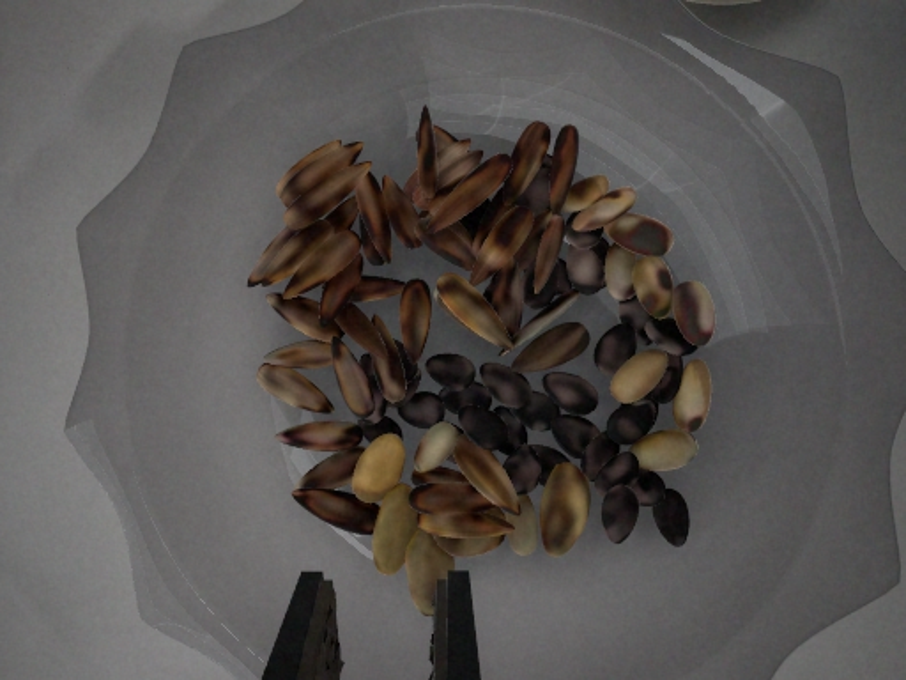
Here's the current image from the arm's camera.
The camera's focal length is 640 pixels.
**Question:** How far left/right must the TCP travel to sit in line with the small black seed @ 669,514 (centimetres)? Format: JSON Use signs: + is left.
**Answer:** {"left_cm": -6.6}

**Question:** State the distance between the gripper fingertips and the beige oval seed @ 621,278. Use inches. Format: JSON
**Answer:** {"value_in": 3.8}

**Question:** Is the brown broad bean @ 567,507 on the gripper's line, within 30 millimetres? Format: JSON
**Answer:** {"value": false}

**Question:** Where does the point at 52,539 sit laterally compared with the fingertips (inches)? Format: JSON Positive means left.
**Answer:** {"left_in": 4.9}

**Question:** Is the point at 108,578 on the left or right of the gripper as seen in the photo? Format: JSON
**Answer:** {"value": "left"}

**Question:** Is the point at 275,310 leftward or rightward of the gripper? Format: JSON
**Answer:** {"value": "left"}

